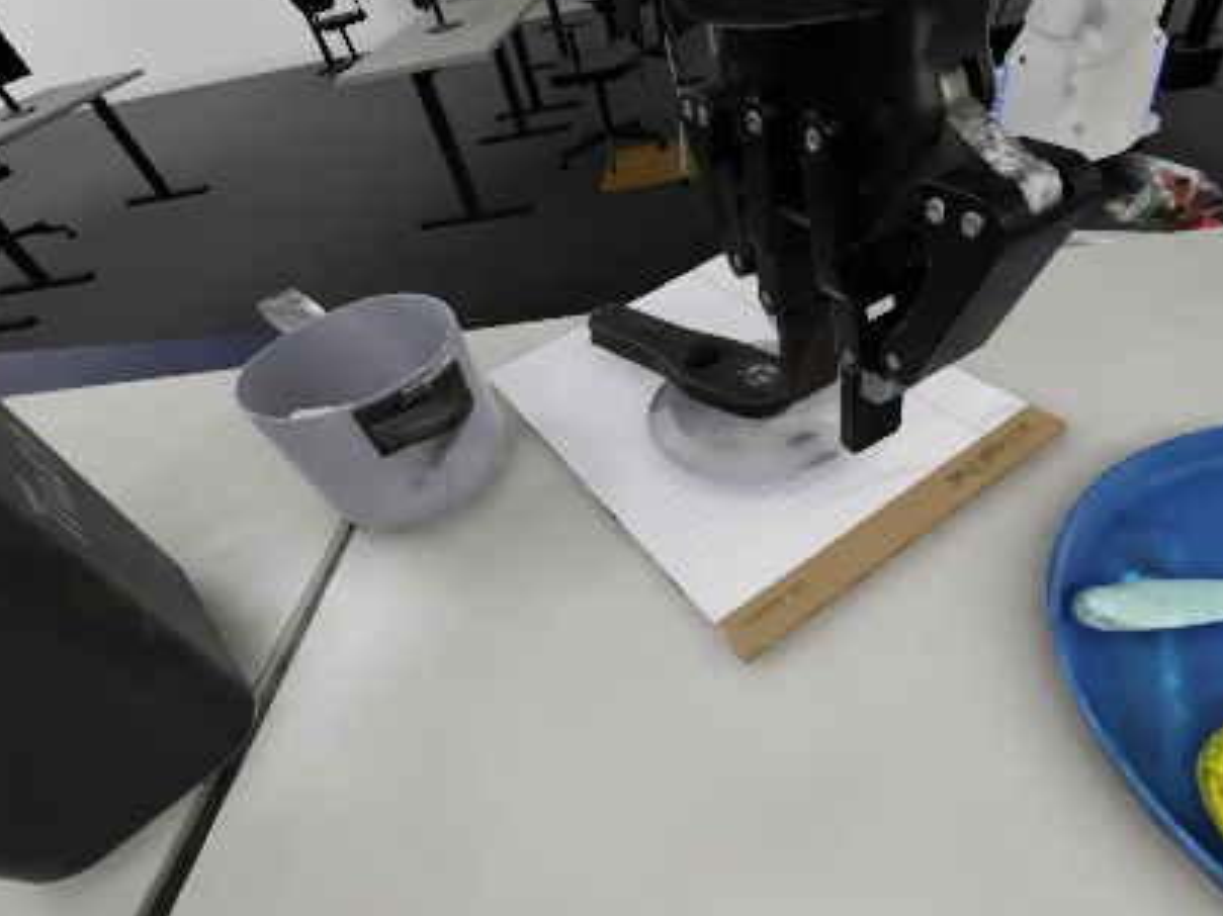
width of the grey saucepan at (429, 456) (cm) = 10.8
